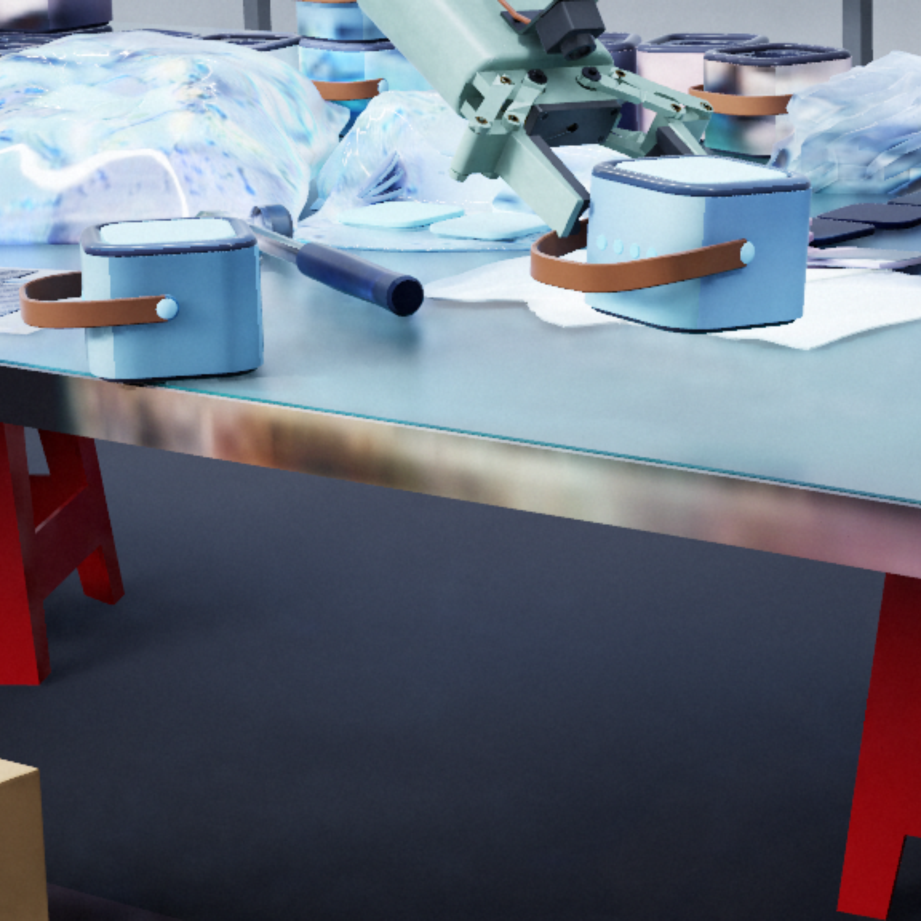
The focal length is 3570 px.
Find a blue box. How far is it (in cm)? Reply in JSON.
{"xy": [753, 266], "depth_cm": 165.0}
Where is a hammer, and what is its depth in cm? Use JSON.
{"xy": [338, 263], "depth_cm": 198.8}
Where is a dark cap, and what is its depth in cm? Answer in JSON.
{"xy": [873, 216], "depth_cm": 218.8}
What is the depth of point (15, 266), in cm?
213.0
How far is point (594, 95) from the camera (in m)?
1.75
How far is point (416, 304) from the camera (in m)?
1.93
